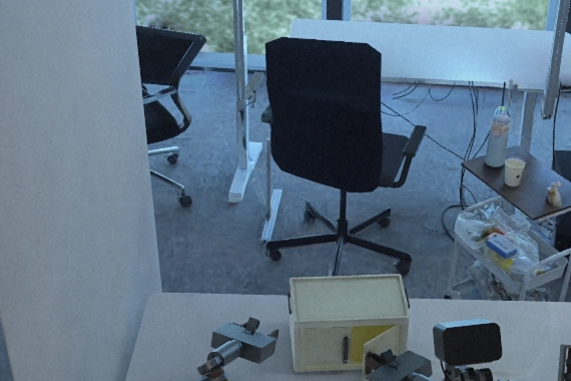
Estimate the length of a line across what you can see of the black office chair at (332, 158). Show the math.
Actual span ≈ 57.7 cm
Edges: (271, 154), (410, 163)
Span in the image = √((410 − 271)² + (163 − 154)²) = 139 px
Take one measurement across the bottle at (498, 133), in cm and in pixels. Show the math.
Actual span ≈ 25.3 cm
Edges: (493, 167), (503, 106)
Span in the image = √((503 − 493)² + (167 − 106)²) = 62 px
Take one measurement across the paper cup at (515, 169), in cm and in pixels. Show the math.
Actual span ≈ 11.4 cm
Edges: (515, 156), (515, 186)
Span in the image = 186 − 156 = 30 px
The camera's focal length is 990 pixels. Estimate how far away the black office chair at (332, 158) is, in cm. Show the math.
Distance from the camera = focal length × actual span ÷ span in the image = 990 × 57.7 ÷ 139 = 411.0 cm
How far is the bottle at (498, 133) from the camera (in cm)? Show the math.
Distance from the camera = focal length × actual span ÷ span in the image = 990 × 25.3 ÷ 62 = 404.0 cm
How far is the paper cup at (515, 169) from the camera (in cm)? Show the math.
Distance from the camera = focal length × actual span ÷ span in the image = 990 × 11.4 ÷ 30 = 376.2 cm
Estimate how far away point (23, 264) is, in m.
1.859
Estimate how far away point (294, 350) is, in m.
2.692
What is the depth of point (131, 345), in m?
2.961
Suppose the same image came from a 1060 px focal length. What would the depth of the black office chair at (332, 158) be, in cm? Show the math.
Distance from the camera = focal length × actual span ÷ span in the image = 1060 × 57.7 ÷ 139 = 440.0 cm
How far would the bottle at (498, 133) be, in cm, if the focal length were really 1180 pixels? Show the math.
Distance from the camera = focal length × actual span ÷ span in the image = 1180 × 25.3 ÷ 62 = 481.5 cm
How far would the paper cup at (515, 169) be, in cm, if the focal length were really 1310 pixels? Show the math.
Distance from the camera = focal length × actual span ÷ span in the image = 1310 × 11.4 ÷ 30 = 497.8 cm
